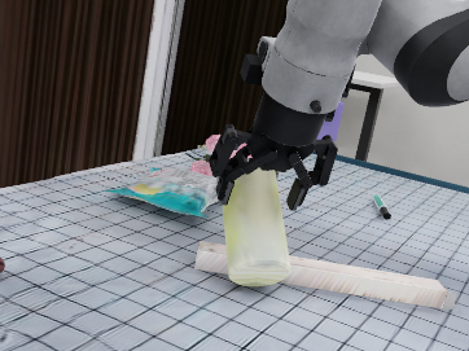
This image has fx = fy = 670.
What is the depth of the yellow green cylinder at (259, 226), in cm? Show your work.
Real size ≈ 7.1 cm
Opposite edges: (225, 232), (283, 223)
Apparent size = sqrt((283 - 225)^2 + (232 - 223)^2) = 59 px
Distance from the camera = focal length * real size / apparent size = 670 * 7.1 / 59 = 80.6 cm
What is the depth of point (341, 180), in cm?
148.7
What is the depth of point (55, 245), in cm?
86.0
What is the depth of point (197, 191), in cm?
106.9
